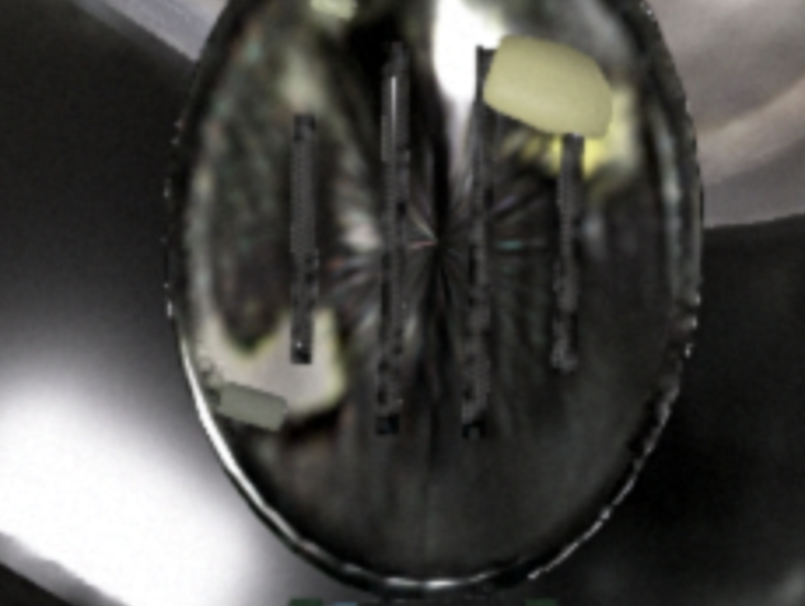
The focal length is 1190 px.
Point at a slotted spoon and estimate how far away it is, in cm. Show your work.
Location: (481, 152)
Edge pixels: (182, 367), (681, 367)
Size in the image = 681 - 182 = 499 px
Real size ≈ 5.5 cm
Depth = focal length · real size / size in the image = 1190 · 5.5 / 499 = 13.1 cm
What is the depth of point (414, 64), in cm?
13.3
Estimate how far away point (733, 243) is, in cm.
16.9
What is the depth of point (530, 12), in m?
0.130
